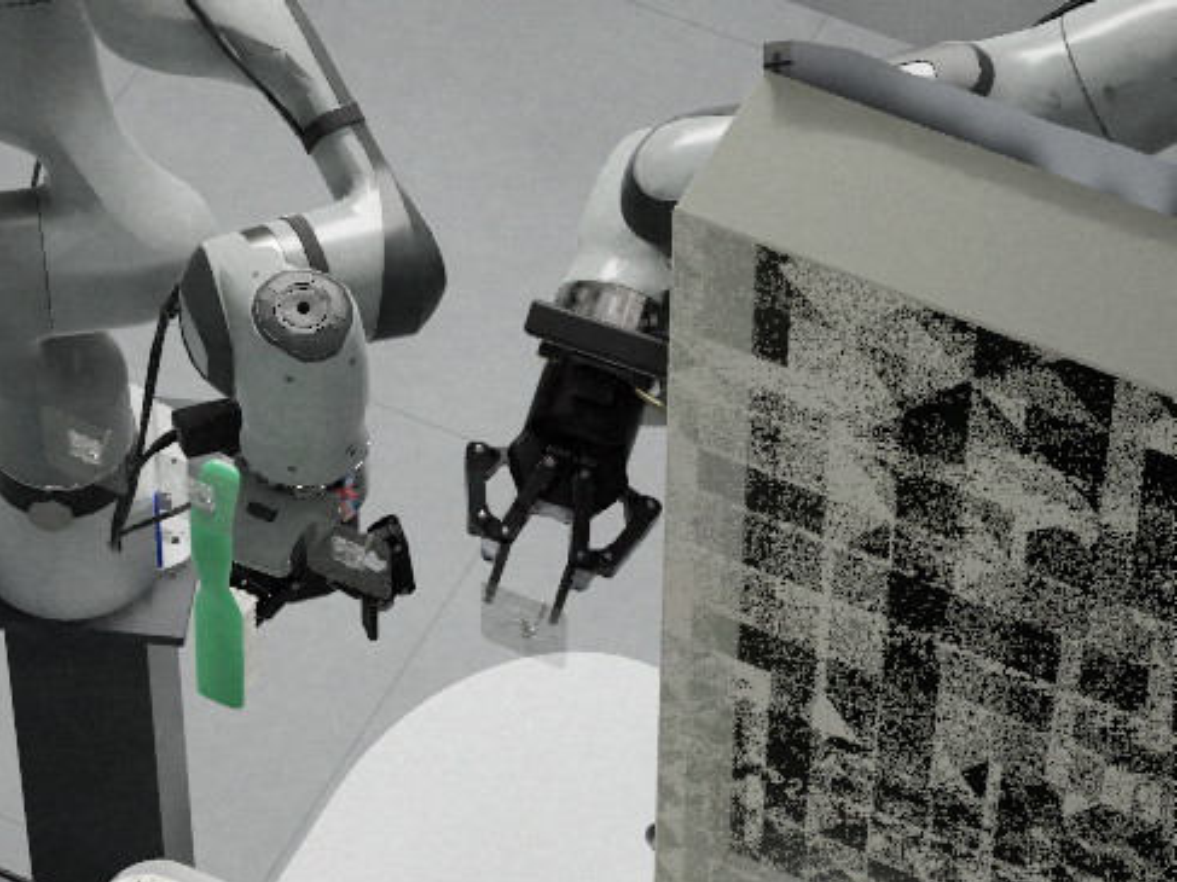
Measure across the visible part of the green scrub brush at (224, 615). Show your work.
Real span ≈ 4.3 cm
Opposite edges: (193, 617), (255, 614)
Span in pixels = √((255 - 193)² + (617 - 614)²) = 62 px
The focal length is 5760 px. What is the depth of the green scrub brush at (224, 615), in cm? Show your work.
Depth = focal length × real span / span in pixels = 5760 × 4.3 / 62 = 399.5 cm
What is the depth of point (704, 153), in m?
3.788
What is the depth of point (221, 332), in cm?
384.9
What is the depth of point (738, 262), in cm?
323.5
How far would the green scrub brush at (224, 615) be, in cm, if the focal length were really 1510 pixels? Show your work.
Depth = focal length × real span / span in pixels = 1510 × 4.3 / 62 = 104.7 cm
